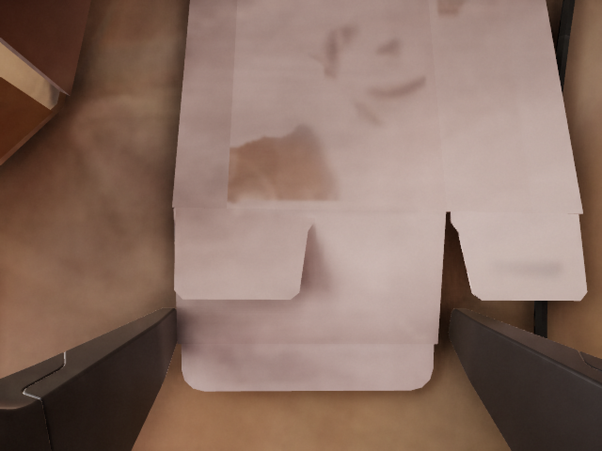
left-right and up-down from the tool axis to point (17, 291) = Left: 0.096 metres and up: 0.010 metres
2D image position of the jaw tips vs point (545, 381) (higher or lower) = Higher
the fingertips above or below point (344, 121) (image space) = Below
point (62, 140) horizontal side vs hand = Left
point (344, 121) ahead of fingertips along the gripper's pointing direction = 0.014 metres
